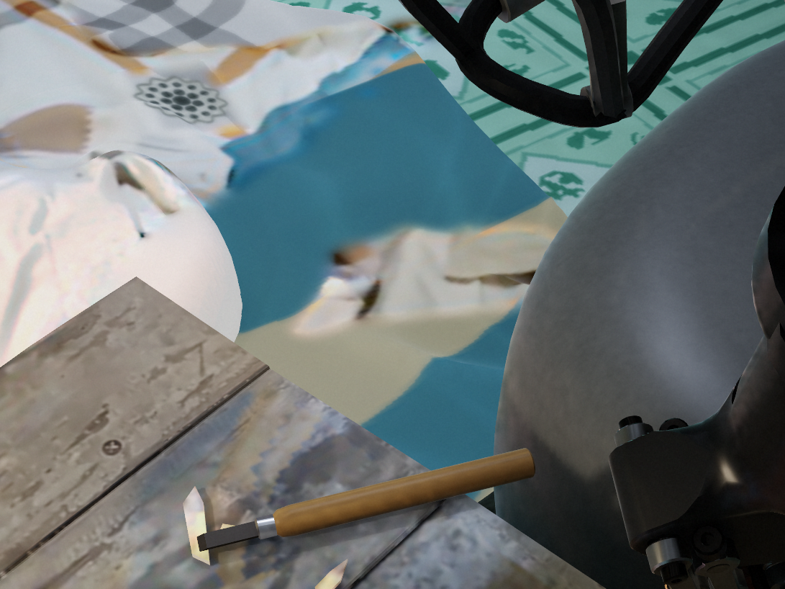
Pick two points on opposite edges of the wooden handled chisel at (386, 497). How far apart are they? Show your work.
Real span ≈ 13.7 cm
Endpoints: (197, 543), (534, 462)
Apparent span = √((534 - 197)² + (543 - 462)²) = 347 px
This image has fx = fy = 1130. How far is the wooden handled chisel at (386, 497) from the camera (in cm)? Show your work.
Depth = focal length × real span / apparent span = 1130 × 13.7 / 347 = 44.6 cm
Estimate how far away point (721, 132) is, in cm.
64.9
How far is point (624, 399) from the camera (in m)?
0.53
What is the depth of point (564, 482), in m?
0.55
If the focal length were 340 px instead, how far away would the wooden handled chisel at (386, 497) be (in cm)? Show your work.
Depth = focal length × real span / apparent span = 340 × 13.7 / 347 = 13.4 cm
